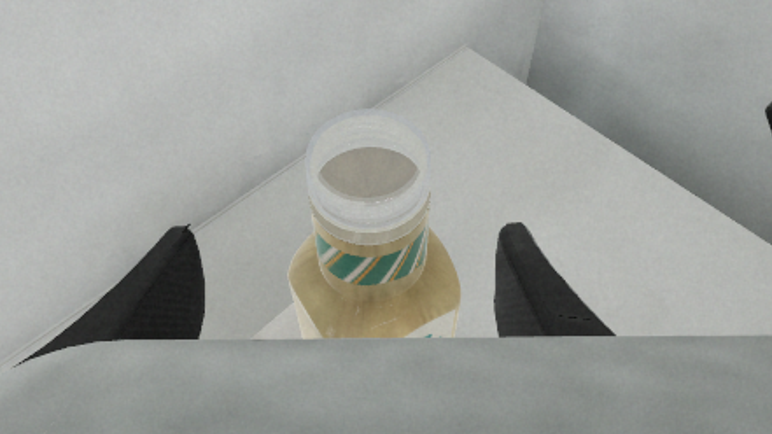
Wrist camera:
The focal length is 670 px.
Q: how much to nudge the hand left or right for the point at (258, 121)
Report lengths in centimetres. Just the number. Use signs: + is left.
A: 10.1
Q: Please report the distance between the fingertips and the point at (39, 154). Report lengths in centimetres. Just the number.
A: 36.0
Q: Say the depth of the point at (258, 121). Report lengths in centimetres. Just the number.
A: 57.6
